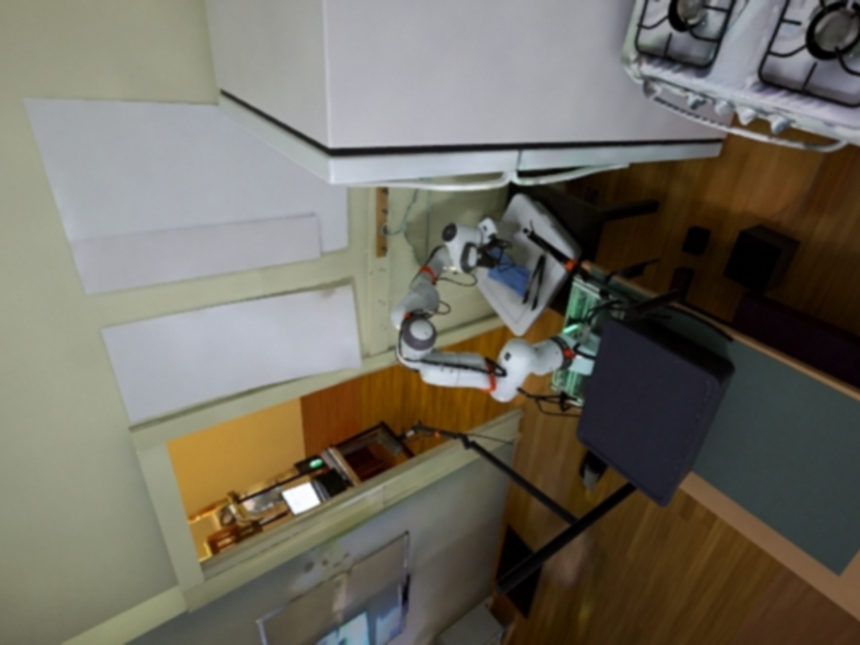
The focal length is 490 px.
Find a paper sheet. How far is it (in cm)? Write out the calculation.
Pixel: (199, 255)
Edge pixels: (193, 228), (198, 276)
Size in pixels = √((198 − 193)² + (276 − 228)²) = 48 px
Actual size ≈ 16.2 cm
Depth = focal length × actual size / size in pixels = 490 × 16.2 / 48 = 165.4 cm
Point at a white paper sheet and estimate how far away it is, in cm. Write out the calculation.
Pixel: (118, 144)
Edge pixels: (183, 229), (188, 103)
Size in pixels = √((188 − 183)² + (229 − 103)²) = 126 px
Actual size ≈ 37.2 cm
Depth = focal length × actual size / size in pixels = 490 × 37.2 / 126 = 144.7 cm
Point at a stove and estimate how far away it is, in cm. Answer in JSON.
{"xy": [776, 31], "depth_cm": 102.2}
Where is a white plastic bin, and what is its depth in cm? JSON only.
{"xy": [554, 274], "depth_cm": 211.2}
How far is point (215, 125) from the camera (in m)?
1.471
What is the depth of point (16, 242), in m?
1.300
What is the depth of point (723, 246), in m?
2.138
